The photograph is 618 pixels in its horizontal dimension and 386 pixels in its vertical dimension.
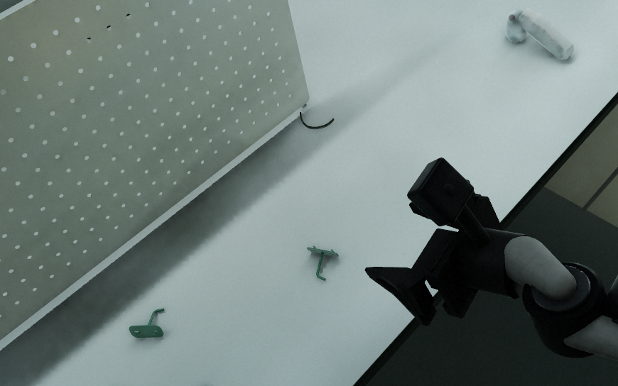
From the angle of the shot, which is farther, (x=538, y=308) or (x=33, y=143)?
(x=33, y=143)

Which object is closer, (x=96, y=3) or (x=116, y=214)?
(x=96, y=3)

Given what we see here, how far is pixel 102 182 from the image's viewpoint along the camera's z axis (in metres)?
0.708

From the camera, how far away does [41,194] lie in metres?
0.656

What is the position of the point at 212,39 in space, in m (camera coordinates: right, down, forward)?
(-0.128, -0.203, 0.706)

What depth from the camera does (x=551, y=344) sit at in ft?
1.325

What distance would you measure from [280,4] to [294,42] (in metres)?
0.073

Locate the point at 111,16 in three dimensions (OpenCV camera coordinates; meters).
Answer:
(-0.219, -0.196, 0.596)

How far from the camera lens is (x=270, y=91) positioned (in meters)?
0.834

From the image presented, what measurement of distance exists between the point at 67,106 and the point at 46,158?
2.69 inches

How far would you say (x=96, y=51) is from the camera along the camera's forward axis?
60.6cm

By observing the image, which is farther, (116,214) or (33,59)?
(116,214)

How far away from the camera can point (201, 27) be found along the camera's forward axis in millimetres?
684

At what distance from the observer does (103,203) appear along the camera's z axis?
727 millimetres

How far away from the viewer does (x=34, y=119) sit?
599 millimetres

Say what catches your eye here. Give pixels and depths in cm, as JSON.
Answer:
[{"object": "white pegboard", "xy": [94, 22], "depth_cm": 58.7}, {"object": "green hook", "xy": [150, 329], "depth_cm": 69.8}, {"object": "small whitish cylinder", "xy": [513, 32], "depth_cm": 91.5}]

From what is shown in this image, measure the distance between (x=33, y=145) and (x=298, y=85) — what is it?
1.352 feet

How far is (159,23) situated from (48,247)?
0.324 metres
